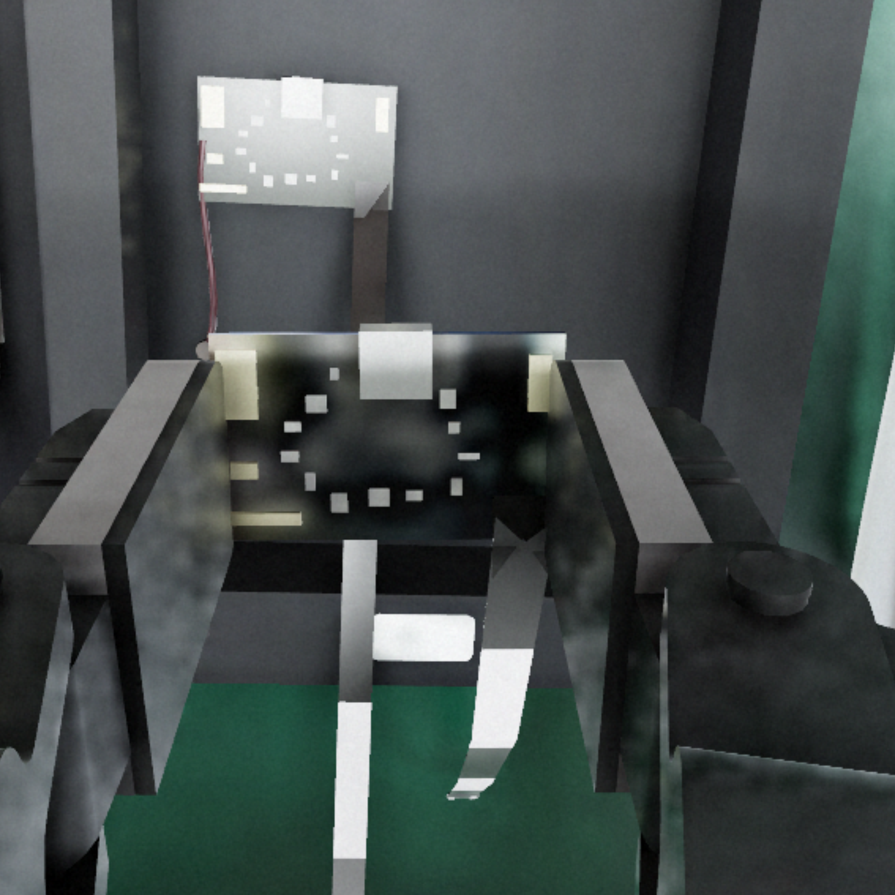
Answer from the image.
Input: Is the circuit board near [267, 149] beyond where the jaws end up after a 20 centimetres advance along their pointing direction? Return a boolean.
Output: false
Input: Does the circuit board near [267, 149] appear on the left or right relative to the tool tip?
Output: left
